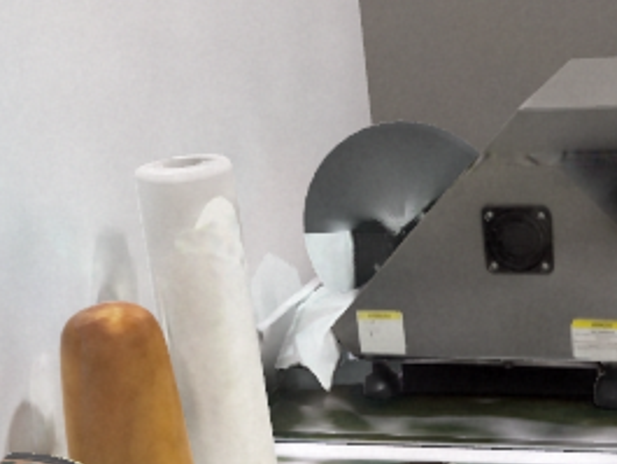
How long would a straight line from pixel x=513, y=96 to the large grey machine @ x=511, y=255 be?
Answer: 0.62 metres
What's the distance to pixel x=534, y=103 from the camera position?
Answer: 2.12 metres
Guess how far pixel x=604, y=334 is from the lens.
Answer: 2.14 metres
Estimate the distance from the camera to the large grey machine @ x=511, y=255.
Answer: 2.15 metres
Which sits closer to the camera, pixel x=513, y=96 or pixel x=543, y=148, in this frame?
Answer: pixel x=543, y=148
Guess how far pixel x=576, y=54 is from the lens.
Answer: 2.66 metres
